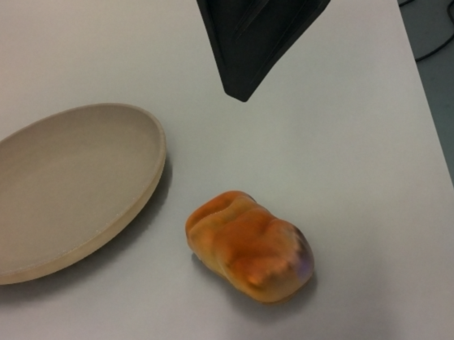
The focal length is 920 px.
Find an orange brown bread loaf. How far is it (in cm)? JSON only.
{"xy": [278, 274], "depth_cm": 59.4}
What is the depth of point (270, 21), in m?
0.432
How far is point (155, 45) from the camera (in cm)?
97.9
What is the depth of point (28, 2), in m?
1.212
